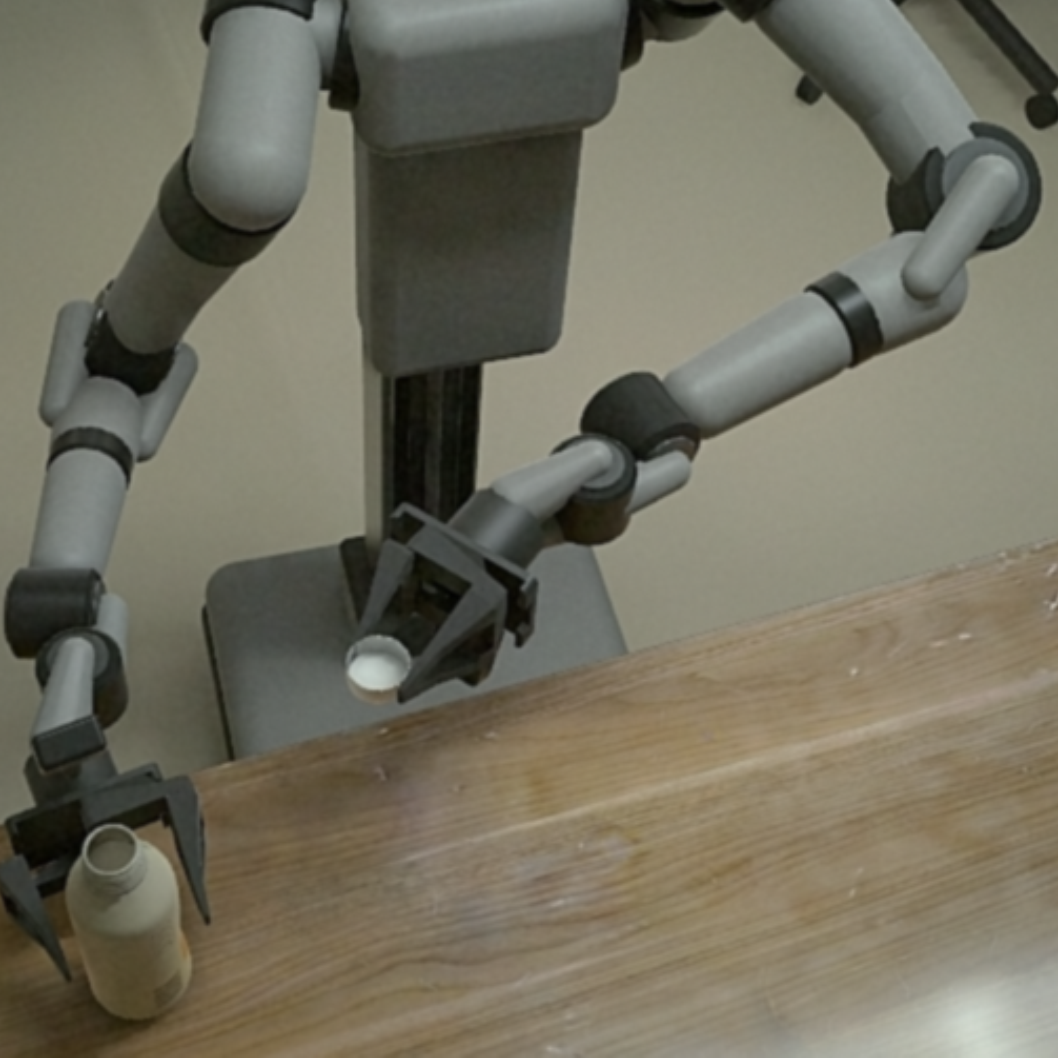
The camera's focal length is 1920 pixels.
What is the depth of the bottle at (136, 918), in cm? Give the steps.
True size ≈ 6.3 cm
Opposite edges: (76, 934), (178, 908)
Size in the image = √((178 - 76)² + (934 - 908)²) = 105 px
Distance = focal length × true size / size in the image = 1920 × 6.3 / 105 = 115.2 cm
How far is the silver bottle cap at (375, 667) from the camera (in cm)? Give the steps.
True size ≈ 4.3 cm
Opposite edges: (360, 697), (391, 637)
Size in the image = √((391 - 360)² + (697 - 637)²) = 68 px
Distance = focal length × true size / size in the image = 1920 × 4.3 / 68 = 121.4 cm
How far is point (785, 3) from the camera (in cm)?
128.2
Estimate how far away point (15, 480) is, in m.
2.612
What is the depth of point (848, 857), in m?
1.327
